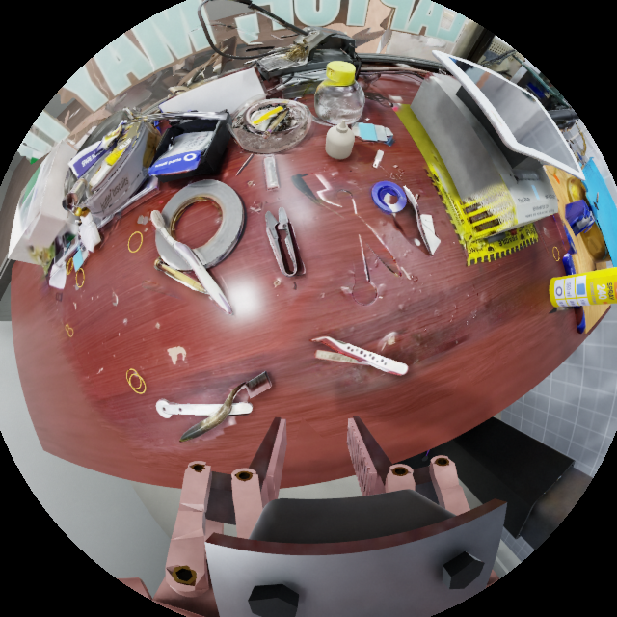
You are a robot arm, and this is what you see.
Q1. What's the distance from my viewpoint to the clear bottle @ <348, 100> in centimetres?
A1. 23.0 centimeters

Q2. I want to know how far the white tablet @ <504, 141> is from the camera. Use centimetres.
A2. 11.2 centimeters

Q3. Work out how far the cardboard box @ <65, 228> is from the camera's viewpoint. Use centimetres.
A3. 22.8 centimeters

